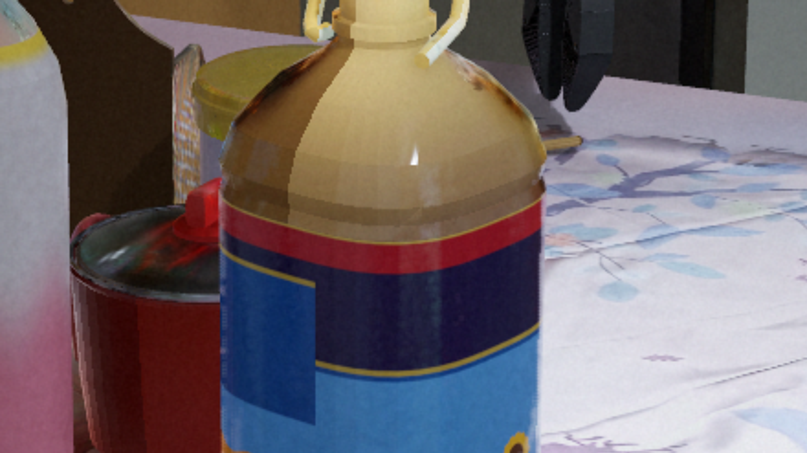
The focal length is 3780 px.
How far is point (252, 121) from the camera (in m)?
1.922
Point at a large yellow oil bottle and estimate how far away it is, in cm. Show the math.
Location: (415, 389)
Endpoints: (220, 320), (542, 320)
Size in the image = 542 − 220 = 322 px
Physical size ≈ 16.7 cm
Distance = focal length × physical size ÷ size in the image = 3780 × 16.7 ÷ 322 = 196.0 cm
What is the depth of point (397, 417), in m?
1.913
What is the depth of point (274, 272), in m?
1.919
